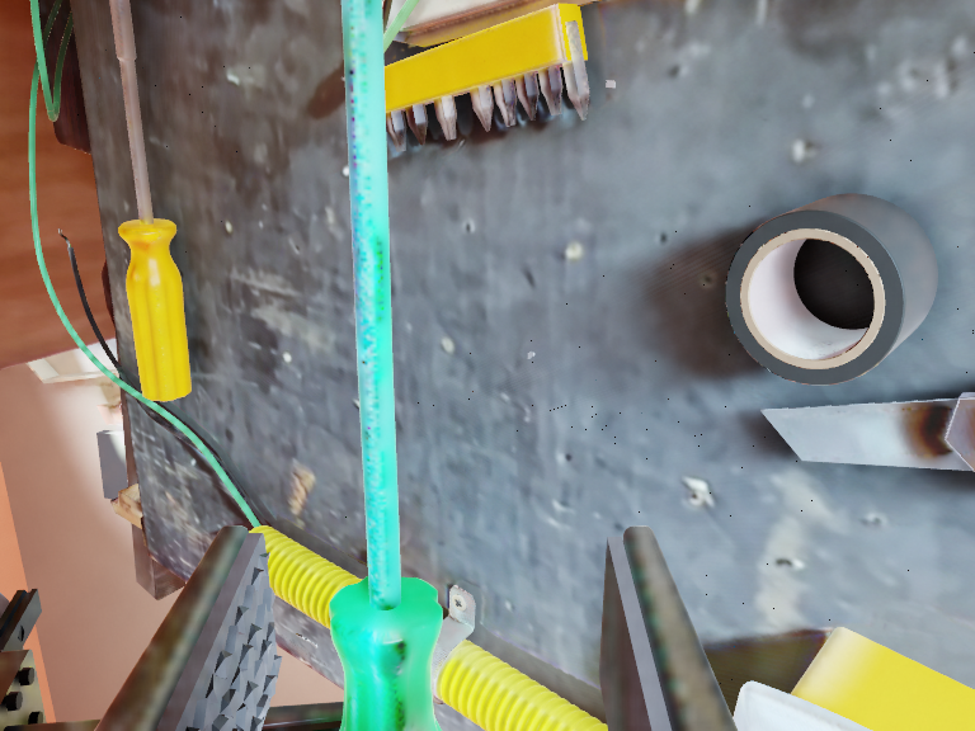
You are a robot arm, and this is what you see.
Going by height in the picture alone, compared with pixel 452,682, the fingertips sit higher.
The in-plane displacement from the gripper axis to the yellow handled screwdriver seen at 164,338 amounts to 14.0 cm to the left and 5.7 cm down.
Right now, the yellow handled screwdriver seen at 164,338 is 31.0 cm from the gripper tips.
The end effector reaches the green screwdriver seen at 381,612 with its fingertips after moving 1.2 cm to the left, 2.1 cm down and 2.5 cm forward.
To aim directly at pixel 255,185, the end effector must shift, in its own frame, up.
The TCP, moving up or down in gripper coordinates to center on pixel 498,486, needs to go 7.8 cm down.
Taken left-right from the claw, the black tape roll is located 7.3 cm to the right.
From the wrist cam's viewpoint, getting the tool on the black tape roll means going up.
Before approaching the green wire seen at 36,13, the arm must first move 19.3 cm to the left and 8.0 cm up.
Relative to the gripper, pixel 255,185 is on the left.
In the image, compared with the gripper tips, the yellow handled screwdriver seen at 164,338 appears higher.
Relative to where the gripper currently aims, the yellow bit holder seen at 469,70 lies 0.2 cm to the right and 6.4 cm up.
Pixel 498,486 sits 18.8 cm from the gripper's fingertips.
